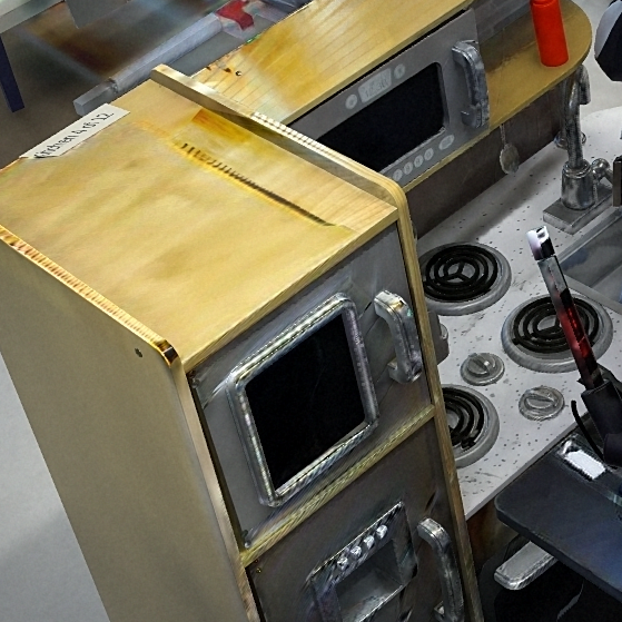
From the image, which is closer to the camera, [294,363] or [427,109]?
[294,363]

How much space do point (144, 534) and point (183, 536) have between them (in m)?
0.115

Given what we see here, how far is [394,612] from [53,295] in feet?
1.801

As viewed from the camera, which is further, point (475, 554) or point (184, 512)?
point (475, 554)

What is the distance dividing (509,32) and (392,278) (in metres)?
0.621

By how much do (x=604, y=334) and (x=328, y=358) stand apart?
53.7cm

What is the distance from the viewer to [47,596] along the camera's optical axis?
2.520m

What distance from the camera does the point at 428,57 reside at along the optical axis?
174.5 cm

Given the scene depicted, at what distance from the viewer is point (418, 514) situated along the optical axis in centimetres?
169.9

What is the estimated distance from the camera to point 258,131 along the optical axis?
1584 mm

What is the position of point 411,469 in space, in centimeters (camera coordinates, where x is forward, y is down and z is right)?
(165.3, 16.4, 10.4)

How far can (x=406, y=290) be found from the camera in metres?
1.527

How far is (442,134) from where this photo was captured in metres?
1.815

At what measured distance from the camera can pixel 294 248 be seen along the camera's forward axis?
1444mm

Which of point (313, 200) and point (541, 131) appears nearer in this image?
point (313, 200)

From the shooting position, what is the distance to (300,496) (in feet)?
5.069

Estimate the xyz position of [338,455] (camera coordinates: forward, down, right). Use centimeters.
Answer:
(153.9, 14.0, 2.7)
